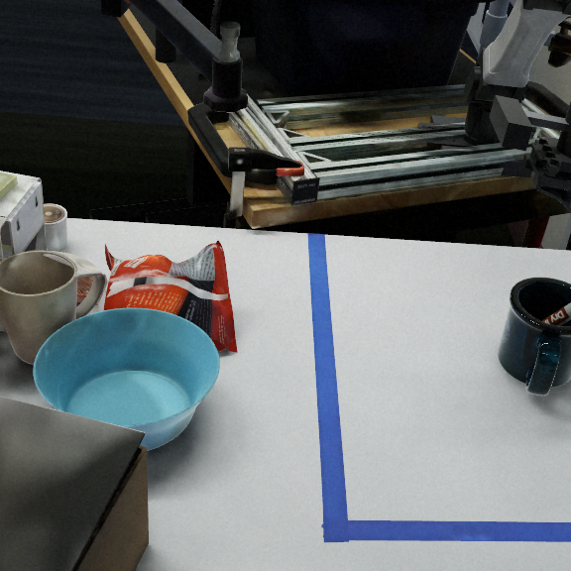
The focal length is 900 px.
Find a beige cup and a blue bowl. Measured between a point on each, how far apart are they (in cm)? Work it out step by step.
Beige cup: pixel (37, 298), depth ~ 90.6 cm
Blue bowl: pixel (118, 366), depth ~ 97.7 cm
Difference across the image ~ 9.5 cm
Depth difference = 97.7 - 90.6 = 7.1 cm
Straight-line distance = sqrt(difference across the image**2 + depth difference**2) = sqrt(9.5**2 + 7.1**2) = 11.9 cm
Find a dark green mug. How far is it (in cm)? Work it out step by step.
Location: (529, 350)
Edges: (520, 381), (564, 281)
Size in the image = sqrt((564 - 520)**2 + (381 - 281)**2) = 109 px
Real size ~ 13.2 cm
Distance = focal length * real size / size in the image = 900 * 13.2 / 109 = 109.0 cm
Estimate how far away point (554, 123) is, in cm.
92.2
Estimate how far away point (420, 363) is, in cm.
107.0
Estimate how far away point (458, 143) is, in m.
1.400
